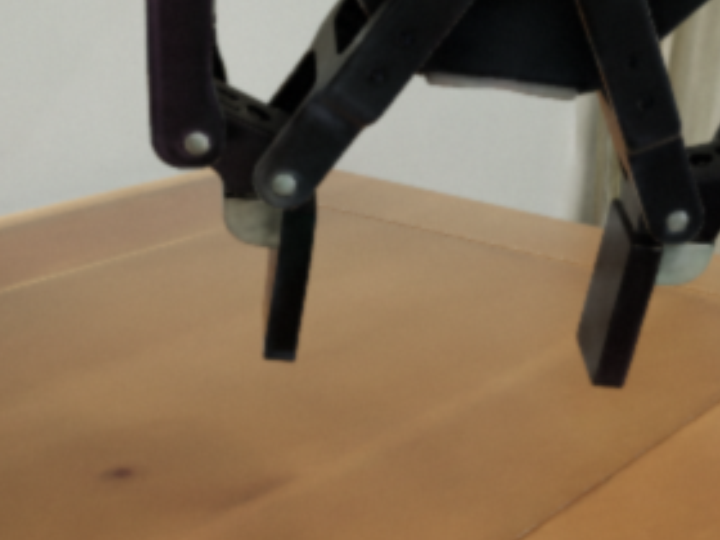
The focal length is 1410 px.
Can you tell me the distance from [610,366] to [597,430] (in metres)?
0.224

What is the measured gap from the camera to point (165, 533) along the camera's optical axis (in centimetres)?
43.8

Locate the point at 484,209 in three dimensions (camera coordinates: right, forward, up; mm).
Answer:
(73, 825, 35)

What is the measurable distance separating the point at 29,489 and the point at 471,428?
0.162 meters

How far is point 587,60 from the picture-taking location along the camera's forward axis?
27.1 cm

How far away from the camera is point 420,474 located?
0.484 meters

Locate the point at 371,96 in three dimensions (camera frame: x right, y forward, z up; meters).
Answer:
(0.002, 0.265, 0.032)

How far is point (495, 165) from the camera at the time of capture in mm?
1199

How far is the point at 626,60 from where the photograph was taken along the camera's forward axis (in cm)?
26.5

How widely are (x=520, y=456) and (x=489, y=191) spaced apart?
0.716 metres

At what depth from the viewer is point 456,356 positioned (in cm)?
59.4

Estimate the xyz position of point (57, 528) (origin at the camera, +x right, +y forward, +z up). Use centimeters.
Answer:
(-9.4, 43.9, -8.0)

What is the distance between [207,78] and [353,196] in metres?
0.577

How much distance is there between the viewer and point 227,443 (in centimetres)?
50.3

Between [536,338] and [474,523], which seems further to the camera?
[536,338]

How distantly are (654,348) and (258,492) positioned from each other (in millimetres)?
221

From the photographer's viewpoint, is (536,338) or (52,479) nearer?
(52,479)

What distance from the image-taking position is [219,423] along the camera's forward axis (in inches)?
20.48

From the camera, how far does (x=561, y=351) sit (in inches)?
23.79

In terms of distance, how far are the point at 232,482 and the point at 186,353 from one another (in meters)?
0.122
